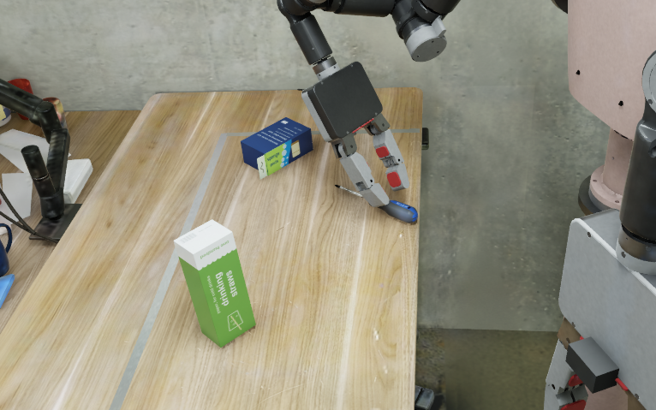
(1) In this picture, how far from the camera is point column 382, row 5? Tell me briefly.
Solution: Its depth is about 4.7 ft.
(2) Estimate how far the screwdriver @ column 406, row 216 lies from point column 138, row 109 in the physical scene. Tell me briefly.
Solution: Best guess: 3.2 ft.
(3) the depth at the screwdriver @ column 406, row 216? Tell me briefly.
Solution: Around 4.9 ft.
